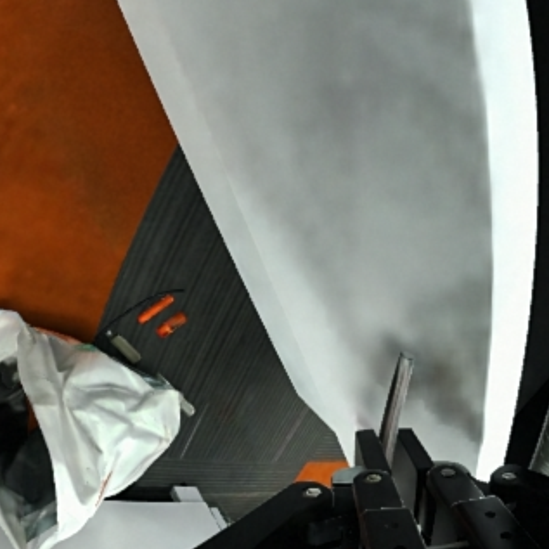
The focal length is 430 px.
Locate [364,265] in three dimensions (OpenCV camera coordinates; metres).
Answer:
(0.027, -0.003, 0.127)

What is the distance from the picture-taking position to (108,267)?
1.888 ft

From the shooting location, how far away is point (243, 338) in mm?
742

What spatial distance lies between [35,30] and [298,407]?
0.830 m

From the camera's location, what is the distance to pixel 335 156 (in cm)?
10.7

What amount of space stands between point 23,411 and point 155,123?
0.465 meters

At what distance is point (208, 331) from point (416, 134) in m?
0.649

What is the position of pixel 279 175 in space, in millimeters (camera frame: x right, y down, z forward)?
(2, -33, 143)

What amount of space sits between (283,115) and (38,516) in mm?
579

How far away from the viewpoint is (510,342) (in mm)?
97

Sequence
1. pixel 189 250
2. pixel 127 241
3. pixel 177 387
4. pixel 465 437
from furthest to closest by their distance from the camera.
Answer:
pixel 177 387, pixel 189 250, pixel 127 241, pixel 465 437

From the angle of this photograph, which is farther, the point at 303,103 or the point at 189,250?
the point at 189,250

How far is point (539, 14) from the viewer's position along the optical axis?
241 mm

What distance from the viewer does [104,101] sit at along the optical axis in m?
0.487

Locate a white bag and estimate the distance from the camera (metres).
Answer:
(89, 465), 0.430 metres

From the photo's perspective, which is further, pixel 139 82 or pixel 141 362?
pixel 141 362

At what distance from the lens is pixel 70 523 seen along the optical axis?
370 millimetres

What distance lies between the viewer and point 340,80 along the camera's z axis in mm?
87
